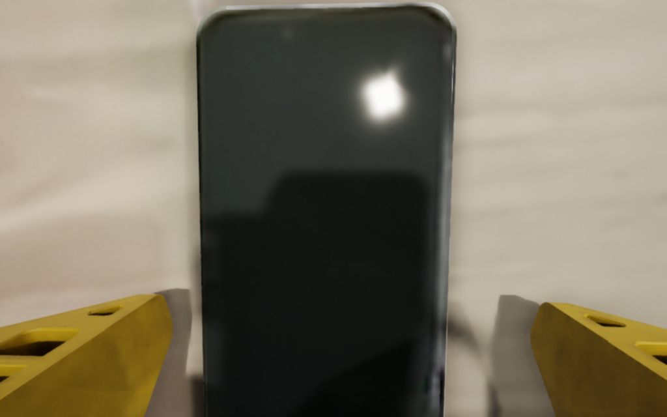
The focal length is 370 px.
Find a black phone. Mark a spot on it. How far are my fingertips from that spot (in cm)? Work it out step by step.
Where the fingertips would meet: pixel (349, 315), depth: about 9.5 cm
Black phone: pixel (312, 335), depth: about 10.4 cm
Ahead = object depth - fingertip depth = 10.4 - 9.5 = 0.9 cm
Right of the fingertips: about -1.0 cm
Down from the fingertips: about 0.8 cm
Distance = sqrt(ahead^2 + right^2 + down^2) = sqrt(0.9^2 + (-1.0)^2 + 0.8^2) = 1.6 cm
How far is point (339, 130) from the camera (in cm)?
9.9
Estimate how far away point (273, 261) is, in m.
0.102
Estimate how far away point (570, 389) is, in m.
0.080
